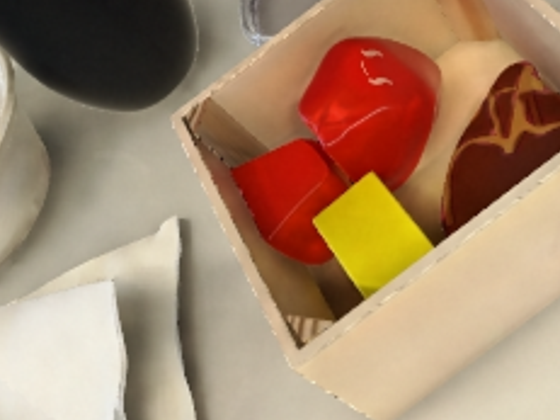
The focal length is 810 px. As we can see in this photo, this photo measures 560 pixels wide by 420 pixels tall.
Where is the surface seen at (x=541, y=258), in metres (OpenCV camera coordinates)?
(0.083, 0.015, 0.246)

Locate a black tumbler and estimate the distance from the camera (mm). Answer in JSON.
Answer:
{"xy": [95, 27], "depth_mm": 388}

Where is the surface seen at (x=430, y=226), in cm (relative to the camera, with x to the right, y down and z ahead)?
(5.8, 0.6, 30.5)

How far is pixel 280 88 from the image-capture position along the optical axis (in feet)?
1.083

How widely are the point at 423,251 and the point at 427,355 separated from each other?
3.4 cm

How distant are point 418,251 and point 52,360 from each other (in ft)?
0.521

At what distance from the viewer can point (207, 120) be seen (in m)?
0.319

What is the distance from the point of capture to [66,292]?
0.344 m

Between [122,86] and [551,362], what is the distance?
252 millimetres

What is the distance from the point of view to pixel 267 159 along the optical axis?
315 millimetres

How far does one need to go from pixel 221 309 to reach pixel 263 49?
0.110 meters

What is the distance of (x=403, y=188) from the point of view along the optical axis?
32.2 centimetres

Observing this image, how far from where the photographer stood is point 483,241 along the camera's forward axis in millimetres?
229

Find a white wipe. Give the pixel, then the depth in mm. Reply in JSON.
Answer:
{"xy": [54, 382], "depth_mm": 340}

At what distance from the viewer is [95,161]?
0.449 m

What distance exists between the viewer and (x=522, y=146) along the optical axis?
287 millimetres

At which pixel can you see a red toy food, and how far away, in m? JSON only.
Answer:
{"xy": [360, 91], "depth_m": 0.294}
